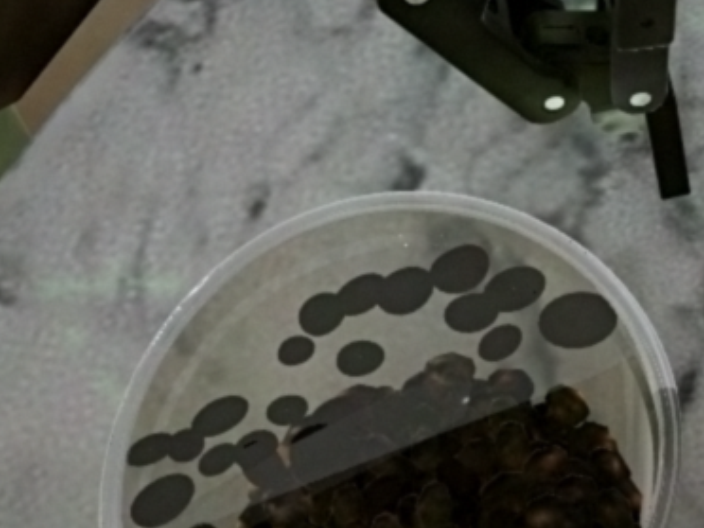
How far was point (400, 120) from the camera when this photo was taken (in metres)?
0.51

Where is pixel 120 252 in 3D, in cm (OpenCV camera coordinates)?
(-6.0, -0.3, 50.6)

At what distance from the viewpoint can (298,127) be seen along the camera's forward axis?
1.686ft

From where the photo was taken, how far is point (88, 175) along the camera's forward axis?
0.52 metres

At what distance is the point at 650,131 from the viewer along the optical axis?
423 millimetres

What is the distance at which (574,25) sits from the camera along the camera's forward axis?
41.2cm

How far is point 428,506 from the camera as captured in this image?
34.4 cm

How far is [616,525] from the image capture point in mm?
336

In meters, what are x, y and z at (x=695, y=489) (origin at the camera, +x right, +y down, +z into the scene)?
(0.078, 0.051, 0.432)

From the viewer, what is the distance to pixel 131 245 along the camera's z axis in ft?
1.66

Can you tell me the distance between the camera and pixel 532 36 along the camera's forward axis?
16.19 inches
